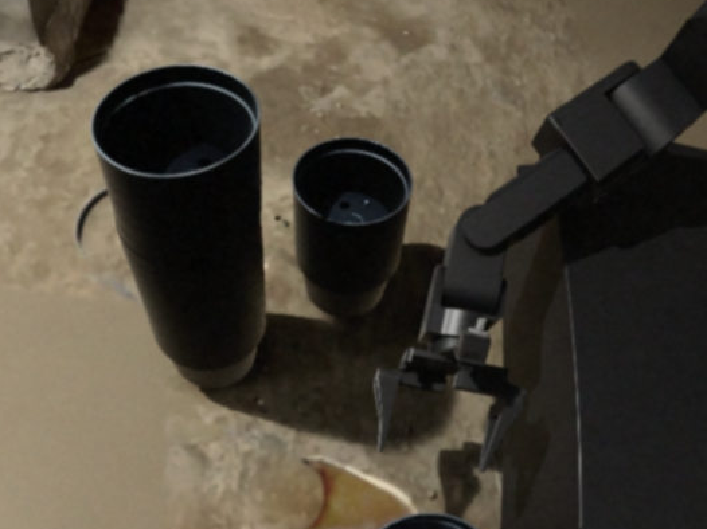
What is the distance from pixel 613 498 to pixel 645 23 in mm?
1350

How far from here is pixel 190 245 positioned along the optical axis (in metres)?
0.516

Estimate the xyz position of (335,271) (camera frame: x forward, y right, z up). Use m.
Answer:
(0.762, -0.022, -0.009)

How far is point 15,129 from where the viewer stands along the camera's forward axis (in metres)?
0.971

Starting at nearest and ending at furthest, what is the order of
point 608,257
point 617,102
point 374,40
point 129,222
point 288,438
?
point 129,222 → point 617,102 → point 608,257 → point 288,438 → point 374,40

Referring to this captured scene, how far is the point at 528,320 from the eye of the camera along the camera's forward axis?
2.561ft

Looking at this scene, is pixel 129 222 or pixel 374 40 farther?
pixel 374 40

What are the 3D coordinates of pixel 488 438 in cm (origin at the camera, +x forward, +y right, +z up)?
(61.2, 13.8, -17.7)

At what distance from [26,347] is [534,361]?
66.7 centimetres

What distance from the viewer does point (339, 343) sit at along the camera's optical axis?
33.96 inches

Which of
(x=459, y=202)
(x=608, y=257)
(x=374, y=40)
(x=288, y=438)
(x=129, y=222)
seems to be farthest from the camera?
(x=374, y=40)

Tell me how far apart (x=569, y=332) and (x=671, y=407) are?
0.145 m

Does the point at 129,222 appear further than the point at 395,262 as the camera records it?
No

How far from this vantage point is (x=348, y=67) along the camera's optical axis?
3.843 ft

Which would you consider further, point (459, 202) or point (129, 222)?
point (459, 202)

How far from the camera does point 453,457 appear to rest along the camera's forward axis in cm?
79.8

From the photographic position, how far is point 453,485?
0.778 meters

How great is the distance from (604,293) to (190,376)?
0.507 meters

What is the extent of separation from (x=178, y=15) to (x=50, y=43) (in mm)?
295

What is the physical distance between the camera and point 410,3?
1.326 m

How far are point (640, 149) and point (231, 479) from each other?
61.5 centimetres

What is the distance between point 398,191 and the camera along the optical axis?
0.775m

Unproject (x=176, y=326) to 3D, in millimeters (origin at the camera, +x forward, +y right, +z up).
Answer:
(632, -182, -67)
